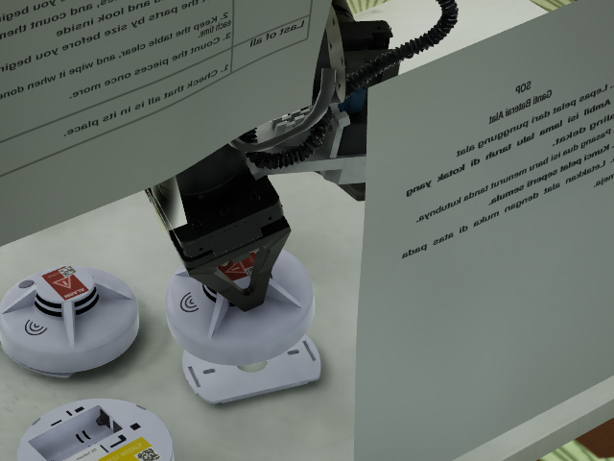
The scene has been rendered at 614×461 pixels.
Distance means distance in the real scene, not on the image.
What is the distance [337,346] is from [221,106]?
18.42 inches

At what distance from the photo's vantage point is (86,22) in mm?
862

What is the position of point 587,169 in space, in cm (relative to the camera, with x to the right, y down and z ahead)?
(15.9, -3.4, 113.8)

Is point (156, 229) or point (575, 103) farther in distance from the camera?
point (156, 229)

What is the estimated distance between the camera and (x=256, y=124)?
3.186 ft

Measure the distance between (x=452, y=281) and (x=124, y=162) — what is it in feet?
0.859

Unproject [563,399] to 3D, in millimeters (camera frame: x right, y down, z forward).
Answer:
(158, 104, 1241)

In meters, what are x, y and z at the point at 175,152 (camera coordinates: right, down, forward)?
(-0.061, -0.036, 0.934)

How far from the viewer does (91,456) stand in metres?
1.241

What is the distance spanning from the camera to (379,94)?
999 mm

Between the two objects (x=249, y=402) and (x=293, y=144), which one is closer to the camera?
(x=293, y=144)

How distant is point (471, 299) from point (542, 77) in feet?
0.452

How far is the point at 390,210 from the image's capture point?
41.31 inches

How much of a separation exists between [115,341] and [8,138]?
0.505 metres

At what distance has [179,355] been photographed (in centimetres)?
137.9

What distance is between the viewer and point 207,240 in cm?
118.7

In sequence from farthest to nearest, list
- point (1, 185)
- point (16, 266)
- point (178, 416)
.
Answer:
point (16, 266), point (178, 416), point (1, 185)

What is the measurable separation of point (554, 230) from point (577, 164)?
0.138 ft

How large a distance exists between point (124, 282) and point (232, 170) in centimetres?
23.7

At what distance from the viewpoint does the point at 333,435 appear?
1.315m

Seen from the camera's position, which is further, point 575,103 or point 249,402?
point 249,402

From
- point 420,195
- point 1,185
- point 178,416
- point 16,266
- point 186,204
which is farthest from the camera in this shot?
point 16,266

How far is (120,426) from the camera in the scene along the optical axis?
126.5cm
